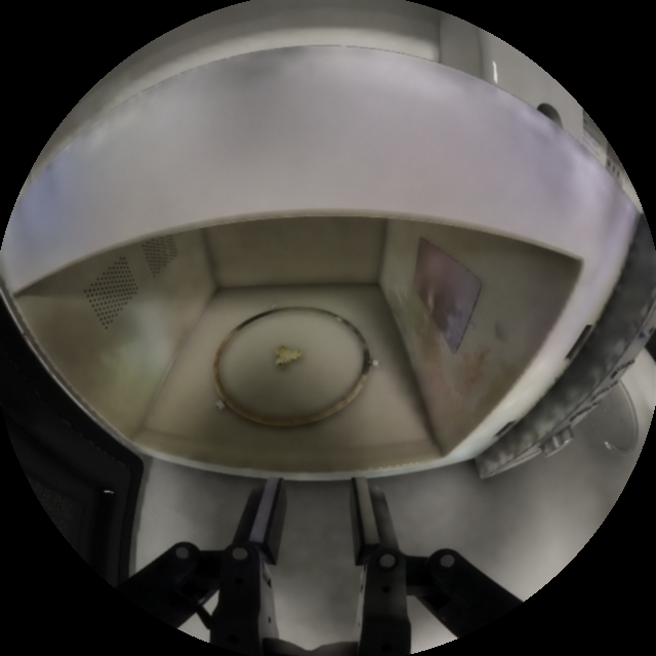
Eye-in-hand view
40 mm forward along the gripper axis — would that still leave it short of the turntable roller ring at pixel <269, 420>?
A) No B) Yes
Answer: B) Yes
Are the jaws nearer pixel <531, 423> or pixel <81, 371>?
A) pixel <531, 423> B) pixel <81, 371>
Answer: A) pixel <531, 423>
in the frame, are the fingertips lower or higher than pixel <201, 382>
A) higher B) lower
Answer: B) lower
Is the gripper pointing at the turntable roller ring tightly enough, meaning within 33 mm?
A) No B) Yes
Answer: A) No
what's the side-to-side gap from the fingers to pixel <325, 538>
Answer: 2 mm right
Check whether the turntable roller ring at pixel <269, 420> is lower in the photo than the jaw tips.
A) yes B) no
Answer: B) no
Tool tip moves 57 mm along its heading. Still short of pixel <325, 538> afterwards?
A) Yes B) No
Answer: B) No
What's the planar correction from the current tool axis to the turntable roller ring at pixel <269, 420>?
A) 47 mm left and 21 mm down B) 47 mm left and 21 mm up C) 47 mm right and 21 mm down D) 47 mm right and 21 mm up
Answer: A) 47 mm left and 21 mm down
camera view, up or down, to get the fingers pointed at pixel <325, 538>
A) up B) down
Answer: B) down
